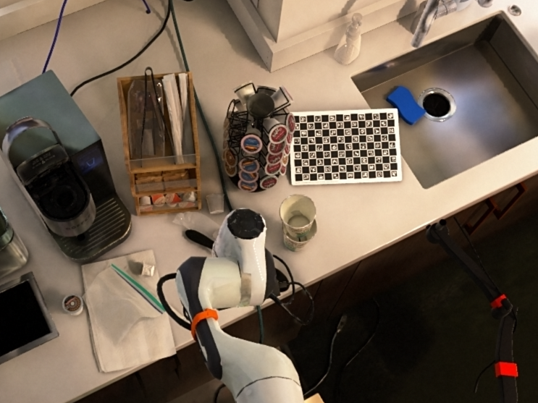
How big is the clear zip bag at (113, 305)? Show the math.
Real span ≈ 14.1 cm
Edge pixels: (95, 321), (140, 285)
Apparent span = √((140 - 95)² + (321 - 285)²) = 58 px
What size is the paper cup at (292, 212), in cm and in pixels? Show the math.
Real span ≈ 8.7 cm
Edge pixels: (279, 207), (312, 221)
Apparent span = √((312 - 279)² + (221 - 207)²) = 36 px
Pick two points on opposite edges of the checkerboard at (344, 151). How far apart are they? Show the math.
Real span ≈ 19.7 cm
Edge pixels: (343, 110), (346, 183)
Apparent span = √((346 - 343)² + (183 - 110)²) = 73 px
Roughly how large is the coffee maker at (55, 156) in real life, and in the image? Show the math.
Real span ≈ 36.1 cm
Edge pixels: (17, 87), (92, 222)
Apparent span = √((92 - 17)² + (222 - 87)²) = 154 px
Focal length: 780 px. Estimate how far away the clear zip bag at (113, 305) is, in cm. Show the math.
Distance = focal length × real span / apparent span = 780 × 14.1 / 58 = 189.6 cm
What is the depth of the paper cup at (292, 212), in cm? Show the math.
Distance = focal length × real span / apparent span = 780 × 8.7 / 36 = 188.5 cm
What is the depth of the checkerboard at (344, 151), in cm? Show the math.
Distance = focal length × real span / apparent span = 780 × 19.7 / 73 = 210.5 cm
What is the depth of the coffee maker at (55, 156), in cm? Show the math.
Distance = focal length × real span / apparent span = 780 × 36.1 / 154 = 182.8 cm
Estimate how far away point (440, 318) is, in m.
2.85
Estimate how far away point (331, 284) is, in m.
2.23
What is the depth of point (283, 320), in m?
2.35
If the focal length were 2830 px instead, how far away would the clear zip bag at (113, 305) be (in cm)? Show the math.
Distance = focal length × real span / apparent span = 2830 × 14.1 / 58 = 688.0 cm
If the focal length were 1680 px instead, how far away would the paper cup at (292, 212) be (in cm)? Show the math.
Distance = focal length × real span / apparent span = 1680 × 8.7 / 36 = 406.0 cm
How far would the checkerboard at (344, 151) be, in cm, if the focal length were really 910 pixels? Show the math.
Distance = focal length × real span / apparent span = 910 × 19.7 / 73 = 245.6 cm
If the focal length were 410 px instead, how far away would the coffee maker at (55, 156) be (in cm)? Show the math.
Distance = focal length × real span / apparent span = 410 × 36.1 / 154 = 96.1 cm
